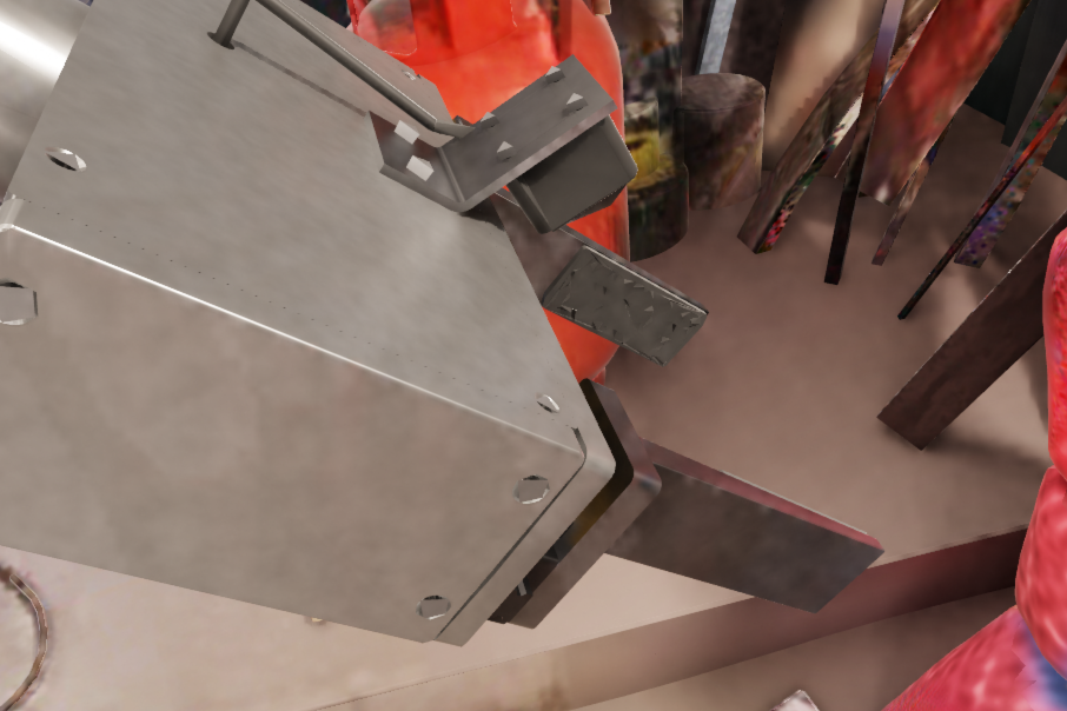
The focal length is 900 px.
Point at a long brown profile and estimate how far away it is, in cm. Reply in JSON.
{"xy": [974, 340], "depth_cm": 84.2}
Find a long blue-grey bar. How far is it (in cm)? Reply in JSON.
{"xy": [720, 13], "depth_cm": 143.8}
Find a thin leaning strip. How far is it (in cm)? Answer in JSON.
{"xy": [1027, 153], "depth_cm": 96.0}
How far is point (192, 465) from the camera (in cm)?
11.1
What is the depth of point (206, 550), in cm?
12.1
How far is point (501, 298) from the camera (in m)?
0.153
